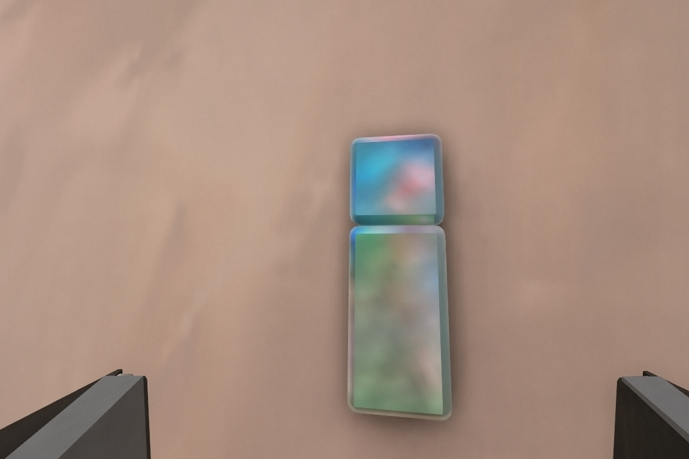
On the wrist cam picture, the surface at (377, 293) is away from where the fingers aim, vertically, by eight millimetres up.
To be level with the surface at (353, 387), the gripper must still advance thirty-three millimetres.
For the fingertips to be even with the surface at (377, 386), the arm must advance thirty-one millimetres.
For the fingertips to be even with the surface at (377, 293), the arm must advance thirty-eight millimetres.
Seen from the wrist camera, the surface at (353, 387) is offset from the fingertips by six millimetres left.
